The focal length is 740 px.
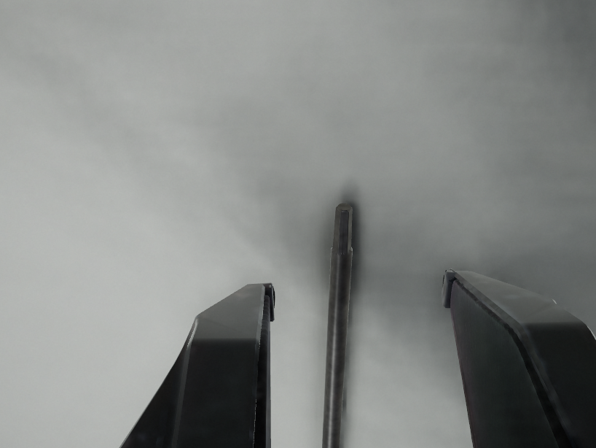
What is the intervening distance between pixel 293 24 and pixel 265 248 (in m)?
0.039

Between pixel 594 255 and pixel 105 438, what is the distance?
0.329 feet

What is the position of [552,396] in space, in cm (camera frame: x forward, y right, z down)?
(6.7, 2.3, 1.6)

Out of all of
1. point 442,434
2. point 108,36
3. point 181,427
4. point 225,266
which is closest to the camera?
point 181,427

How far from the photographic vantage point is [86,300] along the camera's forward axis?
0.128m

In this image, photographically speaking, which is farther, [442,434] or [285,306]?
[442,434]

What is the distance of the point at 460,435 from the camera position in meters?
0.152

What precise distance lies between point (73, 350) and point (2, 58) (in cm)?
5.7

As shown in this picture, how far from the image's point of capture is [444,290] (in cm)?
10.5

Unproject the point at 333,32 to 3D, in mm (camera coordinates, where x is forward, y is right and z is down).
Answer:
(100, 5, -26)

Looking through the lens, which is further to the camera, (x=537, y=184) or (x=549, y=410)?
(x=537, y=184)

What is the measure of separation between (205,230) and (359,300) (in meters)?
0.030

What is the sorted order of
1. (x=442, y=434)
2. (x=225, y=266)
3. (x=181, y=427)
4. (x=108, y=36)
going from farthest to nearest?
(x=442, y=434), (x=225, y=266), (x=108, y=36), (x=181, y=427)

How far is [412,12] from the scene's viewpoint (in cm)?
9.9

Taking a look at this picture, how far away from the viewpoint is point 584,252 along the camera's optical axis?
125 mm

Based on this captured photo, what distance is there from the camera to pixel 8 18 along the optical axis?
98 millimetres

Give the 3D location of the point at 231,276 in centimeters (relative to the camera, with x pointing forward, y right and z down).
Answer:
(12.6, -1.1, 0.9)

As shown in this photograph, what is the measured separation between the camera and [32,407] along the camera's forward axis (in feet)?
0.472

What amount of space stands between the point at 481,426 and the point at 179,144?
58 millimetres

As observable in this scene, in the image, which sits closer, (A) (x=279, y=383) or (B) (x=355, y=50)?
(B) (x=355, y=50)

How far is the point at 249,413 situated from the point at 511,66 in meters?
0.065

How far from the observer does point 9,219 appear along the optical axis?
11.7cm

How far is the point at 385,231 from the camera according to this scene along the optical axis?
12.1 centimetres
